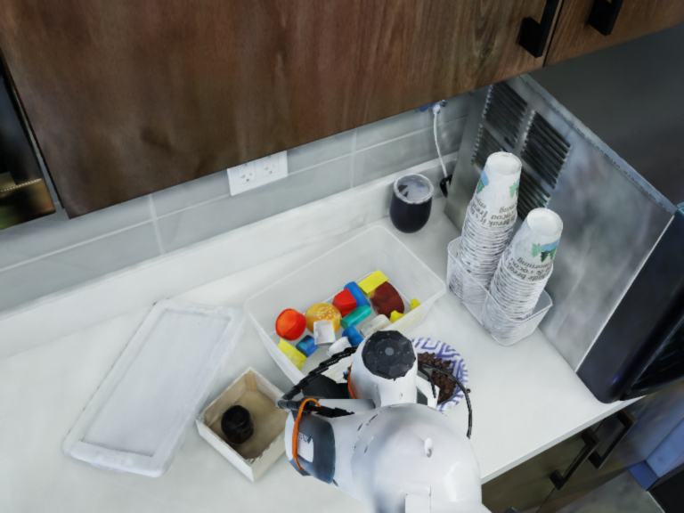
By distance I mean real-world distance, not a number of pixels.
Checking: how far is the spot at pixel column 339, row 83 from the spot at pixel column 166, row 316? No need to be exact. Approximately 0.7m
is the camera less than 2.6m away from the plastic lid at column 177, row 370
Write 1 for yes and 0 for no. 1
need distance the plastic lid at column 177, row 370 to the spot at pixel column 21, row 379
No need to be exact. Approximately 0.3m
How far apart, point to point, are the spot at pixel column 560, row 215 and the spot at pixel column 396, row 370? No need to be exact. Approximately 0.5m
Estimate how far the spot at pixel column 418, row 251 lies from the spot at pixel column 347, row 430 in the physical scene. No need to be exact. Approximately 0.8m
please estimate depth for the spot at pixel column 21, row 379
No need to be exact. Approximately 1.3m
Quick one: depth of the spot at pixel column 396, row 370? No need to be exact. Approximately 0.9m
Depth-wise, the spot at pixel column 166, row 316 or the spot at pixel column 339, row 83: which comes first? The spot at pixel column 339, row 83
